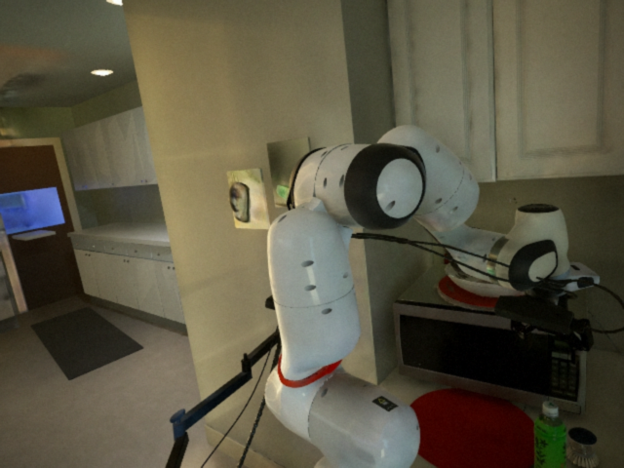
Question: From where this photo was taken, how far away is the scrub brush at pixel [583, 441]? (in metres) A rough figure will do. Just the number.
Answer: 1.0

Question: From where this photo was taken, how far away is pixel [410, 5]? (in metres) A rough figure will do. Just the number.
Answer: 1.3

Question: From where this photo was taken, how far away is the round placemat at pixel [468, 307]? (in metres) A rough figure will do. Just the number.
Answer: 1.2

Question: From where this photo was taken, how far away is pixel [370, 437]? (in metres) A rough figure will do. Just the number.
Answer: 0.5

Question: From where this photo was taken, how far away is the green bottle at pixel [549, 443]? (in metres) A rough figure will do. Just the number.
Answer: 0.9

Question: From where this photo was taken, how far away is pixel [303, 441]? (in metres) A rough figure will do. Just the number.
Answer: 1.8

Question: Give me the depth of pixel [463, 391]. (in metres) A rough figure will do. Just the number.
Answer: 1.3

